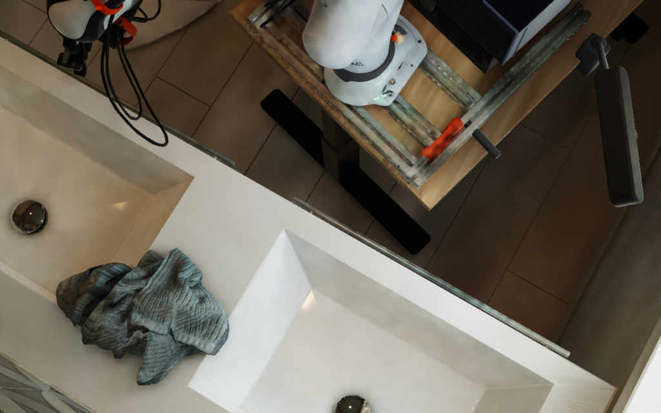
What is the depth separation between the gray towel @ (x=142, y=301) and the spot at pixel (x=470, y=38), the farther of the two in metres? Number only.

0.27

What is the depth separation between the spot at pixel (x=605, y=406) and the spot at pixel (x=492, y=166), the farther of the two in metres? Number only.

1.02

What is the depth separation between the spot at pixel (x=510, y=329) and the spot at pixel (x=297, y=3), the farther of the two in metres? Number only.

0.29

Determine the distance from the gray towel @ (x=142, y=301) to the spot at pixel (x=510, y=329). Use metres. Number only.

0.65

